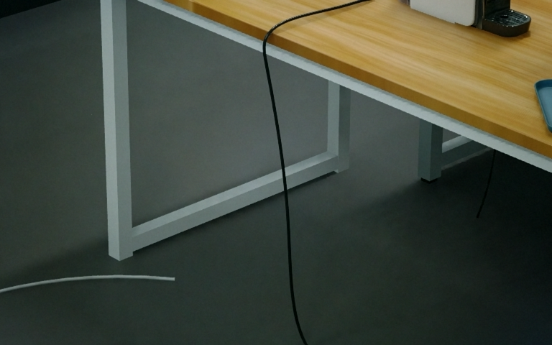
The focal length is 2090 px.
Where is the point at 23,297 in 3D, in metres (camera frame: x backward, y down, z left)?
(-4.745, 0.285, 0.574)

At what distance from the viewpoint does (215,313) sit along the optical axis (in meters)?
4.684

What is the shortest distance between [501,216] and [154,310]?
95.6 cm

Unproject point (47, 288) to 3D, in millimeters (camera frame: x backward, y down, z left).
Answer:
(-4786, 266, 523)

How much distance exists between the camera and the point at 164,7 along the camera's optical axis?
4493 mm

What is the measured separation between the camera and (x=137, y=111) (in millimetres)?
5698

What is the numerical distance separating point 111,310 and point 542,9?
1183 millimetres

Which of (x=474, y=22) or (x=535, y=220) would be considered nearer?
(x=474, y=22)

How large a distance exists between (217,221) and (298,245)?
233 millimetres

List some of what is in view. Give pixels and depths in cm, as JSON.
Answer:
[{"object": "drip grille", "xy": [526, 18], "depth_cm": 422.5}, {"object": "power cord", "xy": [325, 9], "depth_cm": 430.0}]

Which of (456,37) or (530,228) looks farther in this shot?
(530,228)

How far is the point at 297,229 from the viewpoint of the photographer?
5060 mm

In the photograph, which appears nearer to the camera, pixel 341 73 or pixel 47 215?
pixel 341 73

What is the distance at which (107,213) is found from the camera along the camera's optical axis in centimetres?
513.6

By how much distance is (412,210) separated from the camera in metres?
5.155

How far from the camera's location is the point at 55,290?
188.06 inches

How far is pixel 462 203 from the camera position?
17.048ft

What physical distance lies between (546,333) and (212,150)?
122.2 centimetres
